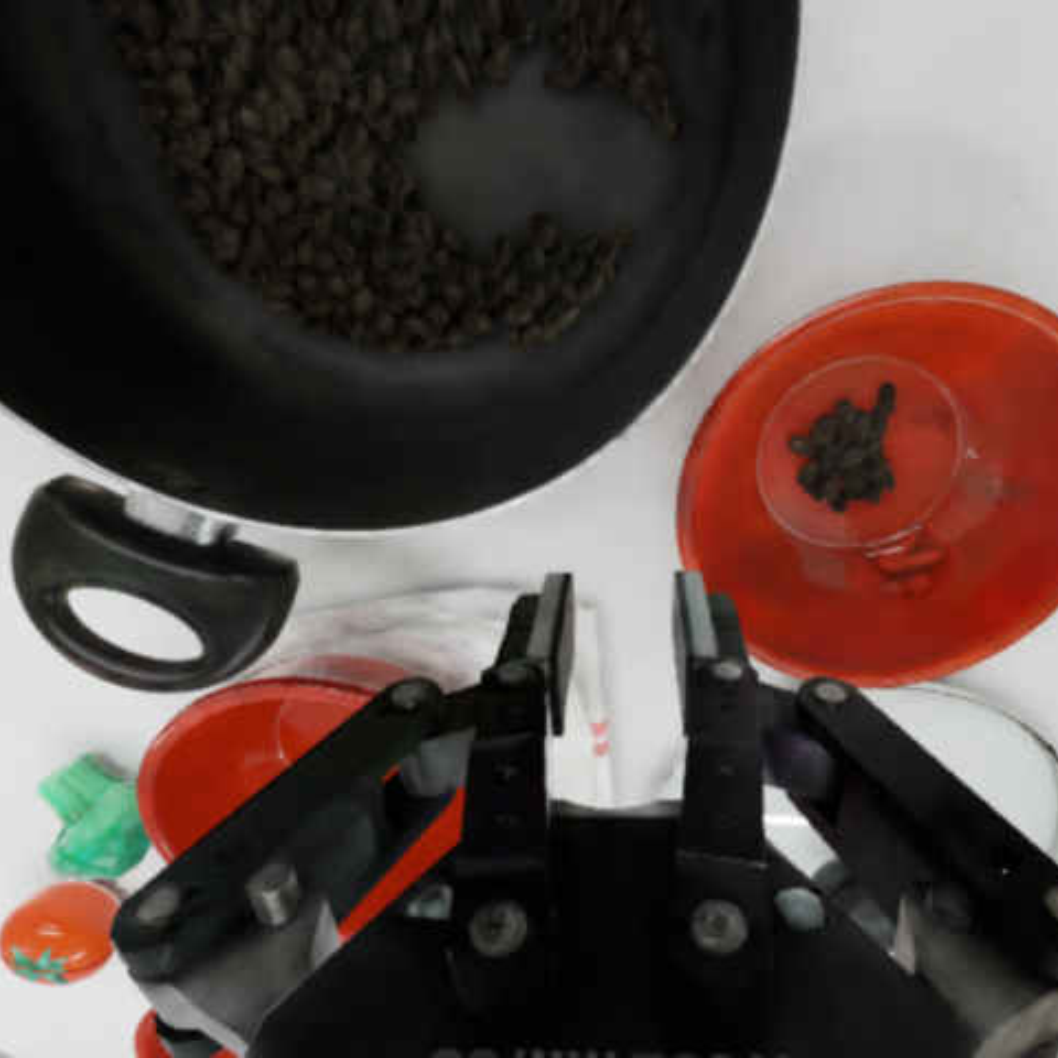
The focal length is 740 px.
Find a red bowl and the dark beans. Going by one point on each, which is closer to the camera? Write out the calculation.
Red bowl: at (975, 481), depth: about 31.7 cm
Dark beans: at (457, 80), depth: about 25.0 cm
Depths: 25.0 < 31.7
Closer to the camera: dark beans
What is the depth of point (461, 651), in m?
0.351
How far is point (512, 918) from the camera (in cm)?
8.7
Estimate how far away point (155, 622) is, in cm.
36.2
